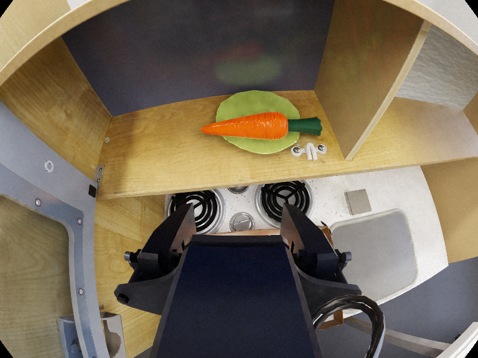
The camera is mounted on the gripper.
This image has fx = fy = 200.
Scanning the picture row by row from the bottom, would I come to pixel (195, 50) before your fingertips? No.
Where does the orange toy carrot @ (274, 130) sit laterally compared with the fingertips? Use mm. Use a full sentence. The sideways correction needed to align the end effector with the orange toy carrot @ (274, 130) is 34 mm right.
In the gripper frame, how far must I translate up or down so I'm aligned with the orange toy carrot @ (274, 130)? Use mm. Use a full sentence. In the gripper's frame, the vertical correction needed to align with the orange toy carrot @ (274, 130) is 48 mm up.
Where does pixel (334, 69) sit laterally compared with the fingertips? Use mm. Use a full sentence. The sideways correction needed to align the end effector with pixel (334, 69) is 107 mm right.
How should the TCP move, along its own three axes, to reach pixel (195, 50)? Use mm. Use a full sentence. Measured from the fingertips in the gripper's own frame, pixel (195, 50) lies 48 mm left, 137 mm up and 115 mm forward.
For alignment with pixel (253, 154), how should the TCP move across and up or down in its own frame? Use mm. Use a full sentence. The sideways and vertical offset from the gripper's axis to pixel (253, 154) is 15 mm right and 20 mm up.
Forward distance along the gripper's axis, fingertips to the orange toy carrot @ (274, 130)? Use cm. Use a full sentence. The orange toy carrot @ (274, 130) lies ahead of the gripper tips, along the gripper axis, by 8.2 cm.
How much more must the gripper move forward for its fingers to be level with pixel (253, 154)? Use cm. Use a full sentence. In the pointing direction, the distance still to close between the jaws and pixel (253, 154) is 9.4 cm.
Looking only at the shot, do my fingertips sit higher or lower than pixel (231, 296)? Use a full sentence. In the shot, the fingertips appear higher than pixel (231, 296).
